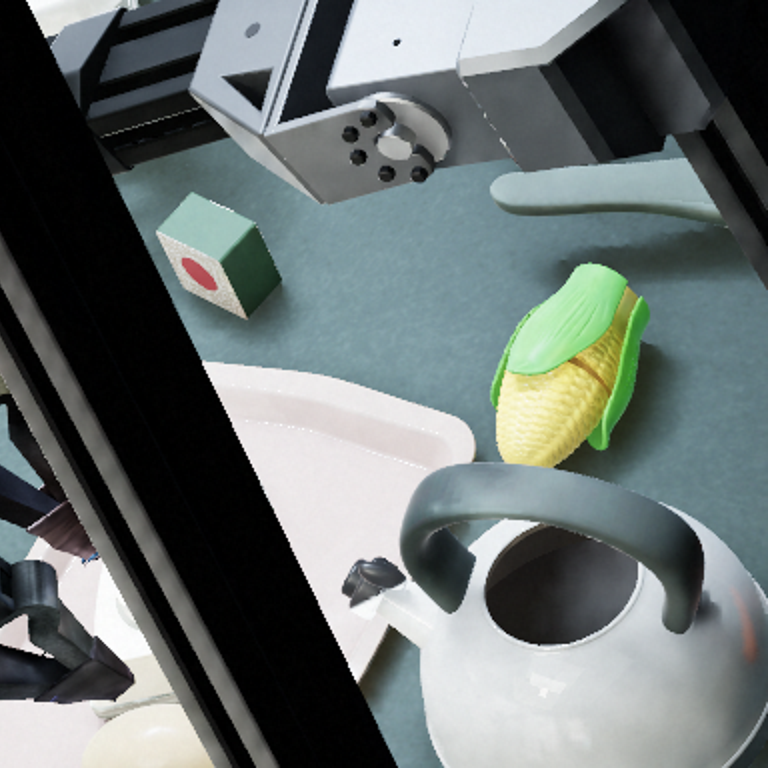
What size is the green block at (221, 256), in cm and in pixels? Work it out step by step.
Physical size ≈ 5.1 cm
Edge pixels: (161, 226), (277, 284)
Size in pixels = √((277 − 161)² + (284 − 226)²) = 130 px
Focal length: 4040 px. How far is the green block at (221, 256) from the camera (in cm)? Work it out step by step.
Depth = focal length × physical size ÷ size in pixels = 4040 × 5.1 ÷ 130 = 158.5 cm
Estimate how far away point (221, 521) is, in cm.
59.9
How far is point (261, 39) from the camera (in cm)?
102.4
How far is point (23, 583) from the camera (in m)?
1.250
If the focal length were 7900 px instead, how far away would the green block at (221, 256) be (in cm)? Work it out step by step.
Depth = focal length × physical size ÷ size in pixels = 7900 × 5.1 ÷ 130 = 309.9 cm
